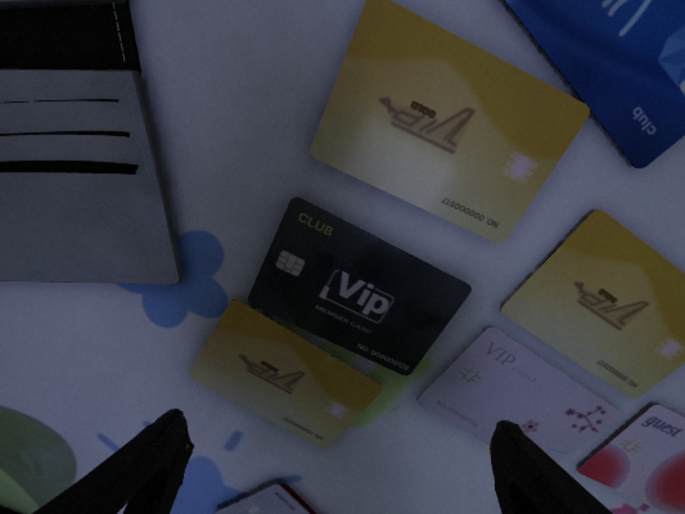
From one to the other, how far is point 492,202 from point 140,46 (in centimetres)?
14.1

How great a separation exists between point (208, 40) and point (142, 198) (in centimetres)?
6.3

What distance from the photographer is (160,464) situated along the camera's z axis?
0.08 meters

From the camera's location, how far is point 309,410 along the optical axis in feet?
0.53

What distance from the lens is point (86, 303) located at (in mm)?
150

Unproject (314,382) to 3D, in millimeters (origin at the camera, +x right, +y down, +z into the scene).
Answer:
(-14, 64, 155)

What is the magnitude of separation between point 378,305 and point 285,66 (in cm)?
9.9

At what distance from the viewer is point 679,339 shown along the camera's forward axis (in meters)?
0.14

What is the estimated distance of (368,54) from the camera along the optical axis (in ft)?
0.37

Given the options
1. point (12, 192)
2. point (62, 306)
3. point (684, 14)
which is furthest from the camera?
point (62, 306)

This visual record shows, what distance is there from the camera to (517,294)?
0.448ft

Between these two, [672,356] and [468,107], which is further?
[672,356]

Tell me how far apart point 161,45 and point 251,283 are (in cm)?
9.4

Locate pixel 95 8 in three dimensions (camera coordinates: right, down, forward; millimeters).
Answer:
(-84, -84, 112)

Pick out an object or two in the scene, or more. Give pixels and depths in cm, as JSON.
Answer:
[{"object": "black vip card", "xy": [391, 285], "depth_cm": 13.8}, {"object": "pale pink floral card", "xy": [524, 378], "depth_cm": 14.9}, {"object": "white card", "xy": [675, 445], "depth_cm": 15.7}]

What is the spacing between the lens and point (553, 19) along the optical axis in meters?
0.11

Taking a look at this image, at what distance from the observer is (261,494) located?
0.583 feet

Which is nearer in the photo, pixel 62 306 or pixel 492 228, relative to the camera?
pixel 492 228
